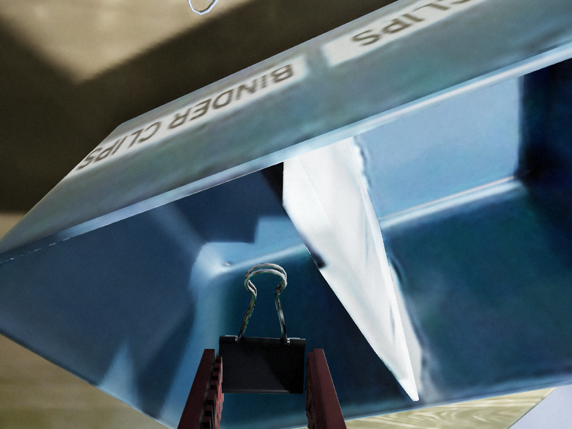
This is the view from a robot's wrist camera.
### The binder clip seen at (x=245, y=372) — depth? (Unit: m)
0.135

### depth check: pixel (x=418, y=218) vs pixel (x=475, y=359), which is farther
pixel (x=418, y=218)

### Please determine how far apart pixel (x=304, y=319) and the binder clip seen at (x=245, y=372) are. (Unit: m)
0.056

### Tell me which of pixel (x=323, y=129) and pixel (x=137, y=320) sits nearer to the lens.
pixel (x=323, y=129)

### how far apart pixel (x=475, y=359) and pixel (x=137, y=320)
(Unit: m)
0.138

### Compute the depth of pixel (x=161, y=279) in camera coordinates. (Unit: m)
0.167

